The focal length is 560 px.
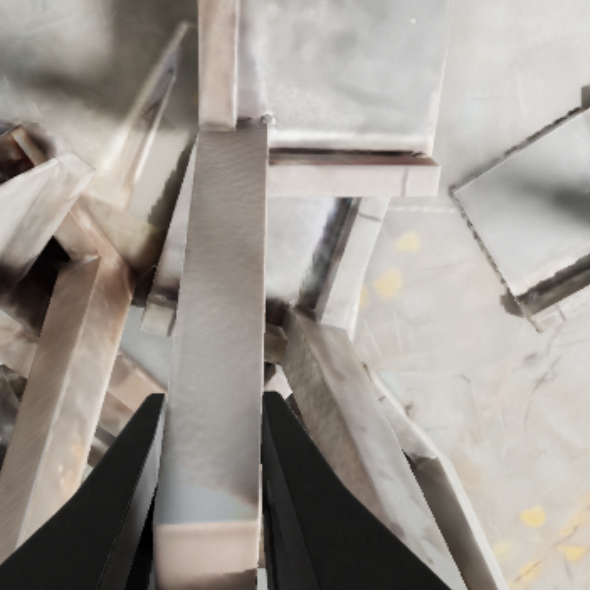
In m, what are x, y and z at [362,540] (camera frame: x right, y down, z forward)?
(0.007, 0.025, 0.068)

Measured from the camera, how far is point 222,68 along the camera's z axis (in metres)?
0.21

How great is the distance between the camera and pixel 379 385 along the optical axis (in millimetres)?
384

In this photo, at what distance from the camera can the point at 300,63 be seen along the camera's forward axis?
0.23 meters

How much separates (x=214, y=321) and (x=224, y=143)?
11.2cm

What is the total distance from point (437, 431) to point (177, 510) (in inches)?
14.33

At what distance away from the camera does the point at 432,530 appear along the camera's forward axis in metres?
0.21

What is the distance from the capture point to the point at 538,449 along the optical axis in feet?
1.49

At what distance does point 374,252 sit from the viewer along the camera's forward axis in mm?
346

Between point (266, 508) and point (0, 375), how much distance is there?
31.3 centimetres

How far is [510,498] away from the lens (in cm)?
47.7

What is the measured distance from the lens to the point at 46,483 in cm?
20.1

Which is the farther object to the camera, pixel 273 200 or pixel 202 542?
pixel 273 200

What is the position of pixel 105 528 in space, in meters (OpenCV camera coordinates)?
(-0.022, 0.025, 0.068)

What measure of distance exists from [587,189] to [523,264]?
5.8 centimetres

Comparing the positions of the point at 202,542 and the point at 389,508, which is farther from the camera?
the point at 389,508

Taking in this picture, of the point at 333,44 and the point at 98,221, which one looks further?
the point at 98,221
